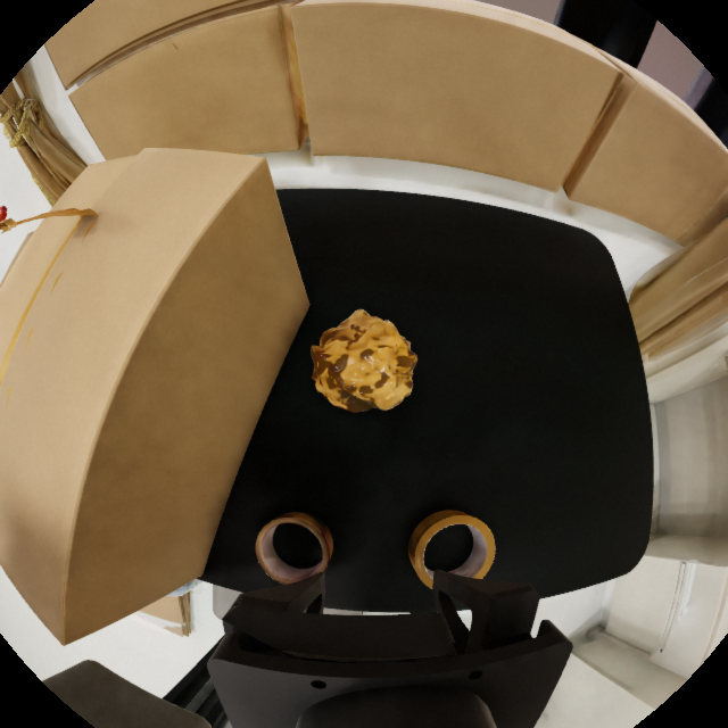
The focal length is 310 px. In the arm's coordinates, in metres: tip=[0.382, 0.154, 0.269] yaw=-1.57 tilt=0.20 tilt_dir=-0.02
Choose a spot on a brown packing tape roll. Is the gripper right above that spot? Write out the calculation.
Brown packing tape roll: pixel (314, 523)
Going straight down, the gripper lands at: (370, 521)
Offset right in the image: about -0.062 m
Offset up in the image: about 0.002 m
Image right, in the arm's axes = (cos(yaw), sin(yaw)) = (cos(-1.57), sin(-1.57)) = (0.001, -1.000)
Image up, in the arm's axes = (-sin(yaw), cos(yaw)) = (1.000, 0.001)
Move = offset right * image right + offset up * image up = -0.062 * (0.001, -1.000) + 0.002 * (1.000, 0.001) = (0.002, 0.062) m
New position = tip + move = (0.382, 0.154) + (0.002, 0.062) = (0.384, 0.216) m
Length of the move = sqrt(0.002^2 + 0.062^2) = 0.062 m
Lined up (within 0.02 m)? 0.062 >= 0.02, so no
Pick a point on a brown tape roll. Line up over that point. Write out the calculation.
Brown tape roll: pixel (482, 546)
Going straight down, the gripper lands at: (370, 521)
Offset right in the image: about 0.130 m
Offset up in the image: about -0.035 m
Image right, in the arm's axes = (cos(yaw), sin(yaw)) = (cos(-1.57), sin(-1.57)) = (0.001, -1.000)
Image up, in the arm's axes = (-sin(yaw), cos(yaw)) = (1.000, 0.001)
Move = offset right * image right + offset up * image up = 0.130 * (0.001, -1.000) + (-0.035) * (1.000, 0.001) = (-0.035, -0.130) m
New position = tip + move = (0.382, 0.154) + (-0.035, -0.130) = (0.347, 0.024) m
Length of the move = sqrt((-0.035)^2 + (-0.130)^2) = 0.135 m
Lined up already (within 0.02 m)? 0.135 >= 0.02, so no
